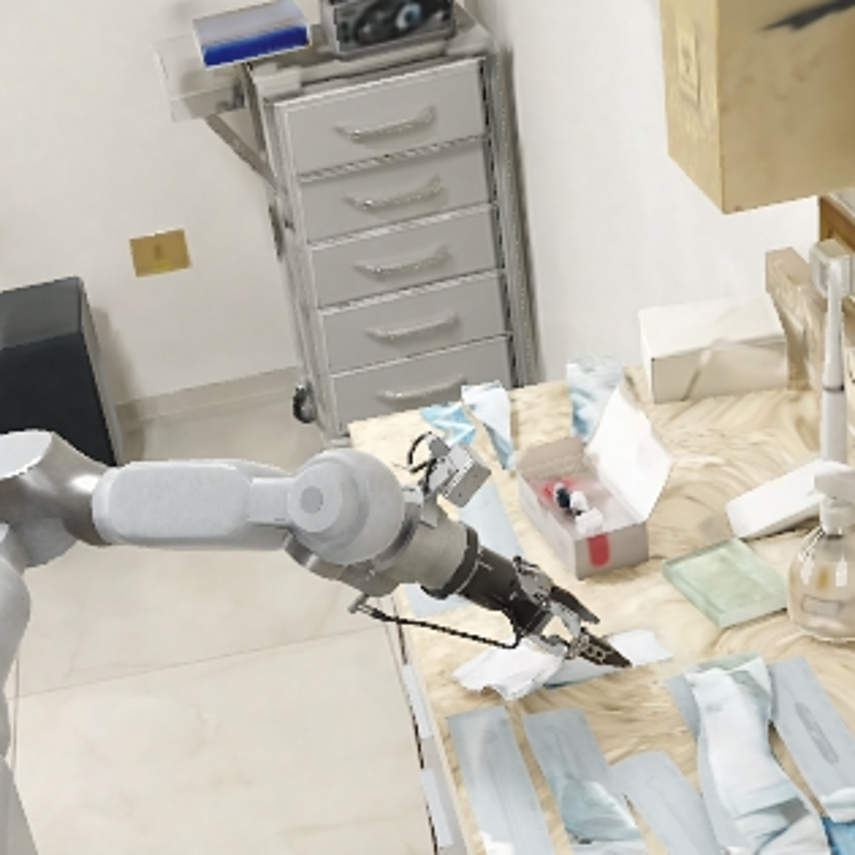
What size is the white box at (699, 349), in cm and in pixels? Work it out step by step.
True span ~ 15.4 cm
Opposite edges: (643, 357), (786, 339)
Span in pixels = sqrt((786 - 643)**2 + (357 - 339)**2) = 144 px
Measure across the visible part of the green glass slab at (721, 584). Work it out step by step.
True span ~ 8.6 cm
Opposite edges: (684, 596), (773, 568)
Span in pixels = sqrt((773 - 684)**2 + (596 - 568)**2) = 93 px
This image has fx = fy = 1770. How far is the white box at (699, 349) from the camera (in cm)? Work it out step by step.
Depth = focal length * true span / span in pixels = 1770 * 15.4 / 144 = 189.3 cm
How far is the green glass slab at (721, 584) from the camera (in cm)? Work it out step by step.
Depth = focal length * true span / span in pixels = 1770 * 8.6 / 93 = 163.7 cm
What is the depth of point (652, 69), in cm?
248.9
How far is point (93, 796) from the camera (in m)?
3.214
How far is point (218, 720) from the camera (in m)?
3.339
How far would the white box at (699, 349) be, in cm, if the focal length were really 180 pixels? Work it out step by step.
Depth = focal length * true span / span in pixels = 180 * 15.4 / 144 = 19.2 cm
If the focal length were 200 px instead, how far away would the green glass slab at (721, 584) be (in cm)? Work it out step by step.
Depth = focal length * true span / span in pixels = 200 * 8.6 / 93 = 18.5 cm
